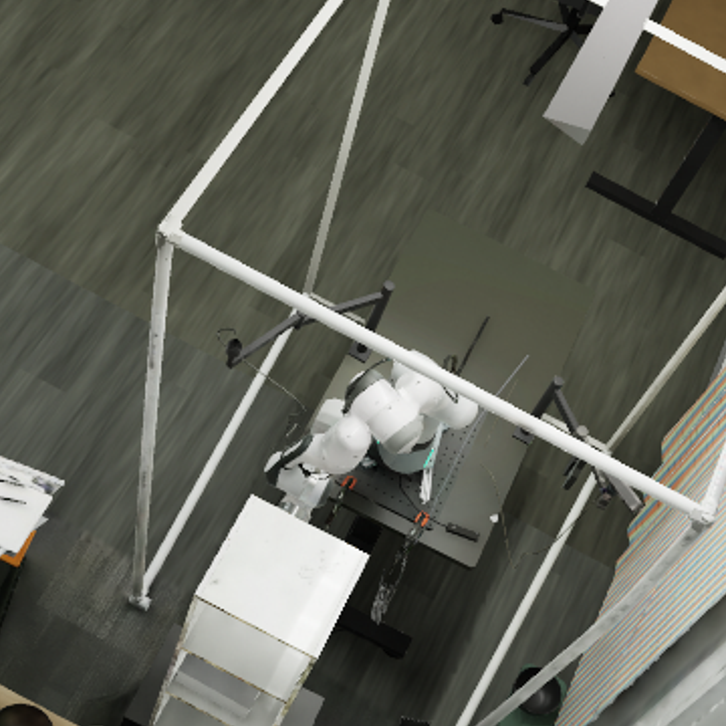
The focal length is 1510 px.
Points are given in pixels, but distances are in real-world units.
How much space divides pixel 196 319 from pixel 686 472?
1825 millimetres

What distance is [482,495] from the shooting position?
14.109ft

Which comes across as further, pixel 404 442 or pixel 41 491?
pixel 41 491

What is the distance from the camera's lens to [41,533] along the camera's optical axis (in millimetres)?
4882

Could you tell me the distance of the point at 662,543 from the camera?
4.641 m

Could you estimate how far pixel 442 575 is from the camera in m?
5.148

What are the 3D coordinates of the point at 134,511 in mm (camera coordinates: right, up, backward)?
(-759, -491, -5004)

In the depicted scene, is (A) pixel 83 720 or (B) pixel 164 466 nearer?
(A) pixel 83 720

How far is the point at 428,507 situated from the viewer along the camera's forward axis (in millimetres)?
4234

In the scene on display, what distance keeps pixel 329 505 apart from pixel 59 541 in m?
0.926

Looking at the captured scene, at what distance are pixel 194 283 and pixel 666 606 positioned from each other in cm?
225.2

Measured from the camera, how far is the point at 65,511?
16.223 ft

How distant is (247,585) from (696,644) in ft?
4.261

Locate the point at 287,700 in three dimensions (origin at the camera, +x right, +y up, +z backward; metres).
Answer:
(-0.182, -0.812, -3.616)

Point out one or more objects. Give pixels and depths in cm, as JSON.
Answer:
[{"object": "white shelf", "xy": [253, 593], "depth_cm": 341.7}]

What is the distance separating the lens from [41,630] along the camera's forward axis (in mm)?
4705

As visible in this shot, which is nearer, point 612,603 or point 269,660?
point 269,660

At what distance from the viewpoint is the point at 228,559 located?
3.448m
